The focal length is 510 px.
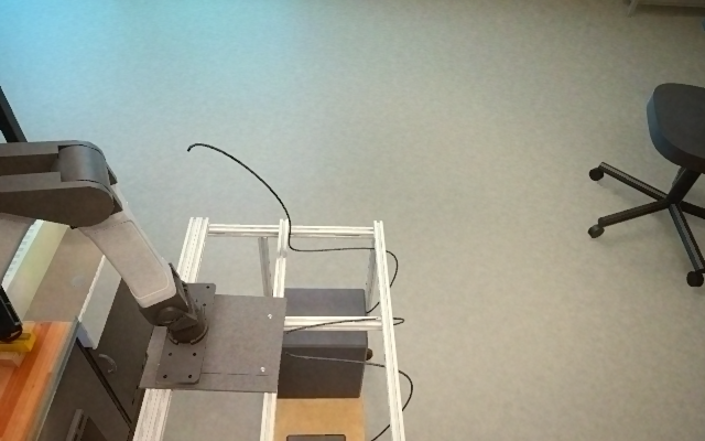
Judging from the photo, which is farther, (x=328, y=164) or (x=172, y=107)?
(x=172, y=107)

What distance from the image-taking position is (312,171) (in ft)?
7.12

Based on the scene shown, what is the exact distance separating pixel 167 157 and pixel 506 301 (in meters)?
1.48

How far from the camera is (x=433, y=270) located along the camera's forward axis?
1837mm

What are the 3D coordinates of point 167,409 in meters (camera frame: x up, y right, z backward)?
(-0.310, -0.303, -0.842)

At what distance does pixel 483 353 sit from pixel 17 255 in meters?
1.29

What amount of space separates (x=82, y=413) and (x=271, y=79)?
1968mm

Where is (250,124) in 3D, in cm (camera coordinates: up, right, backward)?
(44.7, -47.2, -237.7)

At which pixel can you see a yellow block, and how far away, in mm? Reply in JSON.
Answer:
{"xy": [20, 344], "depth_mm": 915}

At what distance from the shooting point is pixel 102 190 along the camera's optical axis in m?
0.58

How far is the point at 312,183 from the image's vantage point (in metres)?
2.12

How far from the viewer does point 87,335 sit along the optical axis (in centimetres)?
103.7

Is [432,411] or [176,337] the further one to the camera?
[432,411]

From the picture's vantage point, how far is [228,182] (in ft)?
6.87

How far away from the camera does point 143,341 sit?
4.704ft

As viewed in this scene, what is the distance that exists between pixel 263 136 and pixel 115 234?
1.71 metres

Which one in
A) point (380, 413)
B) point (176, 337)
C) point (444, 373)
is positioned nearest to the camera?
point (176, 337)

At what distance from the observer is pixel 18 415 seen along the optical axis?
2.850 ft
